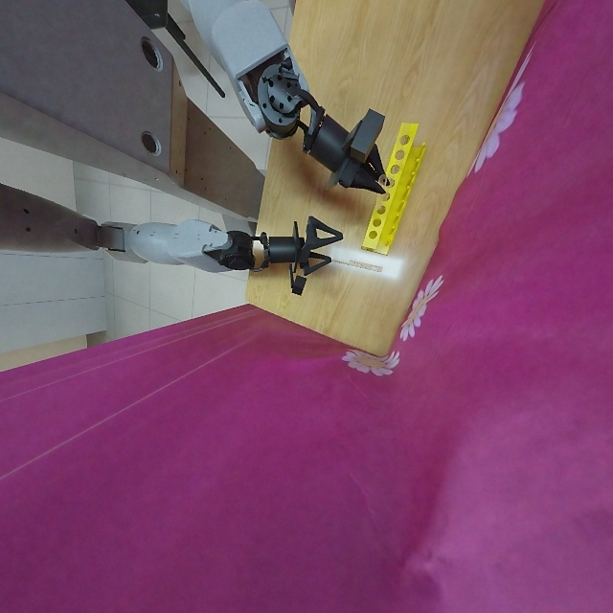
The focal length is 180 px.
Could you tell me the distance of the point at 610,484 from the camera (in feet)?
0.33

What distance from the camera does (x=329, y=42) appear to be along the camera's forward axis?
538mm

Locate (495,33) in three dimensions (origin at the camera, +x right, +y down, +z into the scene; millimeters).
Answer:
(449, -649, 437)

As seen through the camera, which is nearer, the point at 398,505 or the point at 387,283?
the point at 398,505

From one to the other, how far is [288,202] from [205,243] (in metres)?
0.40

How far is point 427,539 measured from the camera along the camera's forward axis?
0.17 metres

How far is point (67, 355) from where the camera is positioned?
339 mm

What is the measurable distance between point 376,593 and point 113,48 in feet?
2.21

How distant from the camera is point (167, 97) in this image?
1.046 feet

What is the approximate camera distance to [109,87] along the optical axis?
0.842ft

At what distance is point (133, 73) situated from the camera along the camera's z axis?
27.4 centimetres

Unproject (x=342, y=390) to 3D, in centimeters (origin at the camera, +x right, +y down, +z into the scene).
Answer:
(7.7, 17.9, 39.5)

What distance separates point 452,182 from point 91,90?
2.421 ft

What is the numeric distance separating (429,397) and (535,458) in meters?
0.15

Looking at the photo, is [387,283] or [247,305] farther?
[247,305]

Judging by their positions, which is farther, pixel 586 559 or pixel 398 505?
pixel 398 505

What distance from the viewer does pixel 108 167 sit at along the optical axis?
399mm
